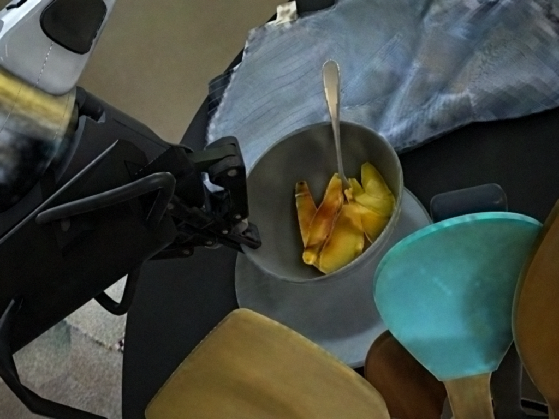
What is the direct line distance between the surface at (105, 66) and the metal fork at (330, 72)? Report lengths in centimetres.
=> 81.5
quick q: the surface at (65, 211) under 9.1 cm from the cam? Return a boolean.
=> False
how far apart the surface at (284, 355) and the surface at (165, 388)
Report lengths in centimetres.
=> 4.6
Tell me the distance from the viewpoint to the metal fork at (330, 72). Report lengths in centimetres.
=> 35.0
